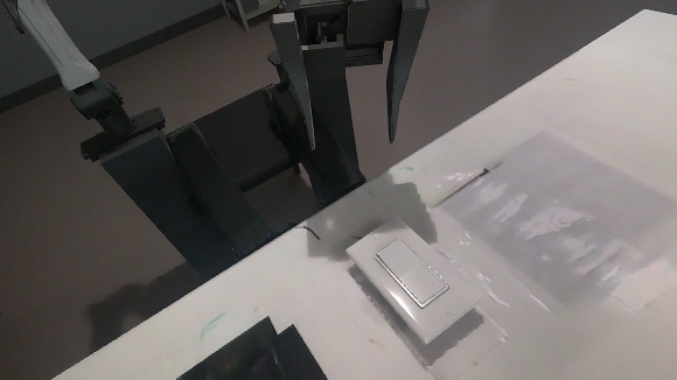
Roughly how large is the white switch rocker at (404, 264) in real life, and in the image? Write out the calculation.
Physical size ≈ 5.9 cm
Edges: (387, 246), (433, 295)
Size in the image = √((433 − 387)² + (295 − 246)²) = 67 px
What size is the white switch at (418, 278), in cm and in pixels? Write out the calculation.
Physical size ≈ 10.9 cm
Edges: (375, 228), (455, 321)
Size in the image = √((455 − 375)² + (321 − 228)²) = 123 px
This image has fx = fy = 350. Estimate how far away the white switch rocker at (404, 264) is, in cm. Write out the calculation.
Distance from the camera = focal length × physical size ÷ size in the image = 350 × 5.9 ÷ 67 = 30.8 cm
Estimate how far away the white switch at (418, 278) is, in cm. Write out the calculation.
Distance from the camera = focal length × physical size ÷ size in the image = 350 × 10.9 ÷ 123 = 31.0 cm
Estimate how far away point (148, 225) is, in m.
1.546
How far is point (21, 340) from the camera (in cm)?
129.0
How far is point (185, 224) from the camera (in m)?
0.997
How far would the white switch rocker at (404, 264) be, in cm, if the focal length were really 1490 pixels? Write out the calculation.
Distance from the camera = focal length × physical size ÷ size in the image = 1490 × 5.9 ÷ 67 = 131.2 cm
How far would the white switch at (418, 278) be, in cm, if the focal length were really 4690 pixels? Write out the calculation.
Distance from the camera = focal length × physical size ÷ size in the image = 4690 × 10.9 ÷ 123 = 415.6 cm
